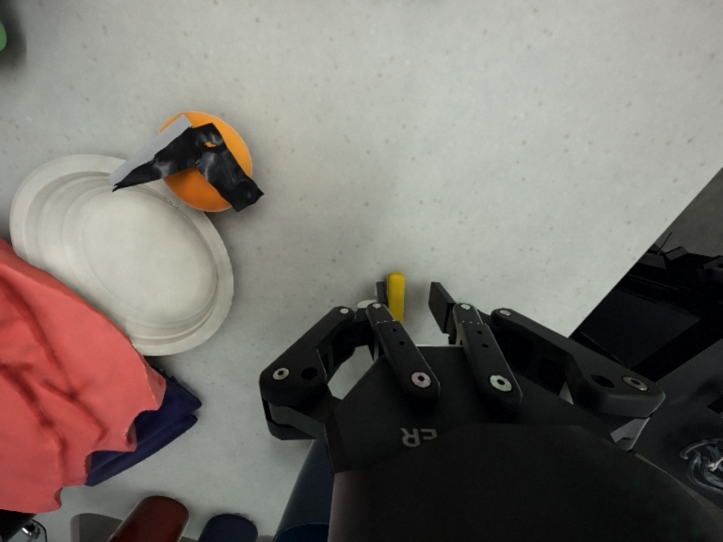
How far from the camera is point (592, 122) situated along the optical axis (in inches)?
5.48

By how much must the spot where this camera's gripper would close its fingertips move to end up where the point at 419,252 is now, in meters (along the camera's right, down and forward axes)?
(0.010, -0.031, 0.000)

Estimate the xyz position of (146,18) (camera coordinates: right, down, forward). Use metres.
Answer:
(-0.128, -0.150, 0.130)

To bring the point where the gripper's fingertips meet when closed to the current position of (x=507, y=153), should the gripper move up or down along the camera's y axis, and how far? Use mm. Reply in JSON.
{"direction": "up", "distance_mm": 95}

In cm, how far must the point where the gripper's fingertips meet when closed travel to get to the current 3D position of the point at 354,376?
10.5

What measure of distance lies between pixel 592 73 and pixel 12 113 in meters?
0.376

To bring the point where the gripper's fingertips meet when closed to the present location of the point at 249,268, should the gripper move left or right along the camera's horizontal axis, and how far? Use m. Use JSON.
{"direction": "left", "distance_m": 0.127}

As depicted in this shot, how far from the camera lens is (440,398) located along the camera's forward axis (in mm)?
71

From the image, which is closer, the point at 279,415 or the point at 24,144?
the point at 279,415

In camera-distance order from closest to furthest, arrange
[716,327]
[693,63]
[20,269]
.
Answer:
[693,63] < [20,269] < [716,327]

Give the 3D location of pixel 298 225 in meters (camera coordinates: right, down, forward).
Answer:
(-0.048, -0.035, 0.167)

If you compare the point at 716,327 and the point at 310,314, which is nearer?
the point at 310,314

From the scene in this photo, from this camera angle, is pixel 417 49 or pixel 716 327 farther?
pixel 716 327

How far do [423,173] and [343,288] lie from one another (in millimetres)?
105

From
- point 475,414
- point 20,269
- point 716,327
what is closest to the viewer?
point 475,414

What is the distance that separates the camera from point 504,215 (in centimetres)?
16.0

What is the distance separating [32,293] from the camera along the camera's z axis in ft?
0.507

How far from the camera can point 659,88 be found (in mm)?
133

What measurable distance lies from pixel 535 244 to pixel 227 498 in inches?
18.04

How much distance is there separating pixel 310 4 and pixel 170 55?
0.300 feet

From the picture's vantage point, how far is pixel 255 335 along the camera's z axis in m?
0.201

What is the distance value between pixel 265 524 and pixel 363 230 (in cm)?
42.9

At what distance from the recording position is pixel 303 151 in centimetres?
15.0

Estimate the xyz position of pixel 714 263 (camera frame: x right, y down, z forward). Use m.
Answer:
(0.411, -0.009, 0.255)

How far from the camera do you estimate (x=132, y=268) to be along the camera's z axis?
0.182 metres

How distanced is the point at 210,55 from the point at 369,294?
0.188 metres

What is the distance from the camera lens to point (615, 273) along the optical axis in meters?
0.171
